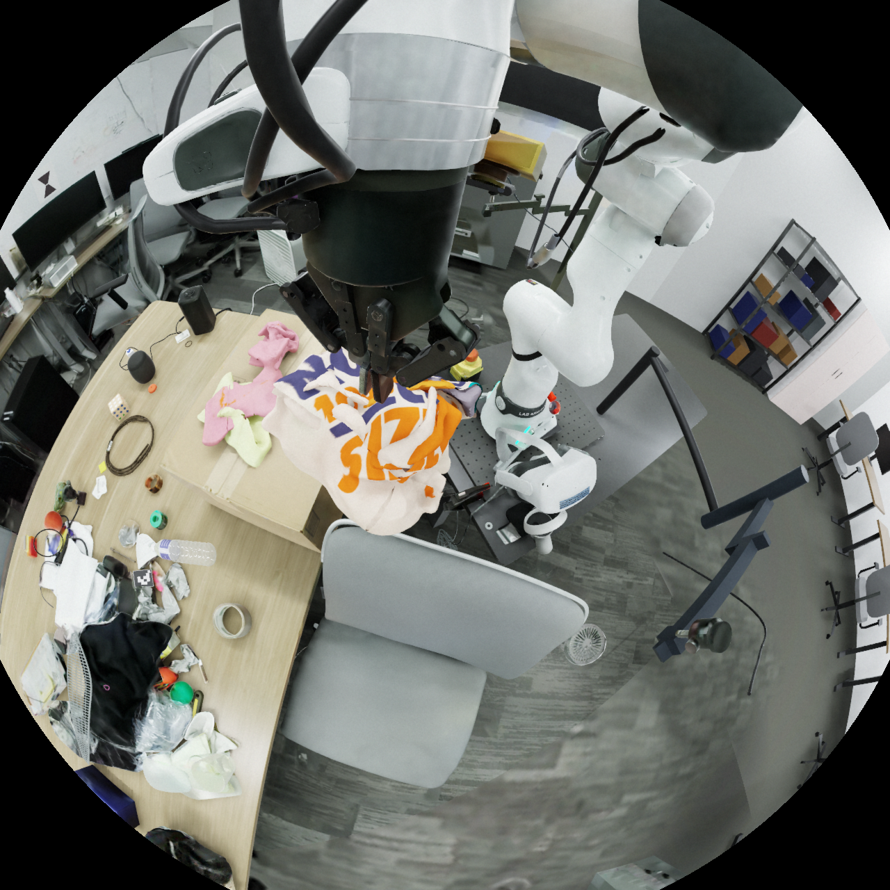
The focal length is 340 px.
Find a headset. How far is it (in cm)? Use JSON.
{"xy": [548, 483], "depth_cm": 61.7}
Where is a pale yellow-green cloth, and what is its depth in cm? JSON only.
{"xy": [243, 438], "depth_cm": 54.8}
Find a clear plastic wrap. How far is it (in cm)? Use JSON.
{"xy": [178, 719], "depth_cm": 43.0}
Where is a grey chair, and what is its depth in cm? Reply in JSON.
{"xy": [410, 662], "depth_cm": 81.4}
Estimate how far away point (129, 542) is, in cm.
63.0
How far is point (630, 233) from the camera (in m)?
0.396
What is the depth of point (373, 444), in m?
0.271
